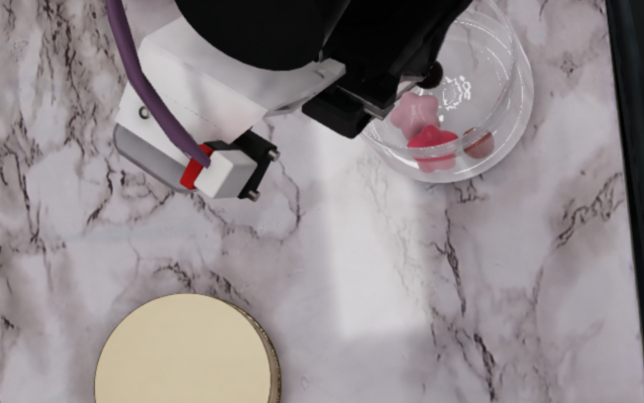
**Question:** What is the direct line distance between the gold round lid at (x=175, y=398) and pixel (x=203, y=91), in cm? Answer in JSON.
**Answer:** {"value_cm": 24.9}

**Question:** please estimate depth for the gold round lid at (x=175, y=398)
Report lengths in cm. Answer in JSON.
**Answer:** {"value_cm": 114.5}

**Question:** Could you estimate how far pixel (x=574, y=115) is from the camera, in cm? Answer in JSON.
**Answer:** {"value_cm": 115.1}

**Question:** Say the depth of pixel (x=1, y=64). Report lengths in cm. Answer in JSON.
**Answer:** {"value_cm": 121.4}

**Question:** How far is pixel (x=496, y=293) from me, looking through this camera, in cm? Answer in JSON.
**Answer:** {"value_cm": 114.1}

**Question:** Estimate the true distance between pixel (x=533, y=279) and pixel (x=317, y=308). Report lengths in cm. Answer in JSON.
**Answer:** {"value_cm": 9.8}

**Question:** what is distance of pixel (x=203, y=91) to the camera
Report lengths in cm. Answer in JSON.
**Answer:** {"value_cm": 93.2}

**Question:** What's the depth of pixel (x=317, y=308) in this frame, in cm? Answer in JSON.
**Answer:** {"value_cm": 115.6}

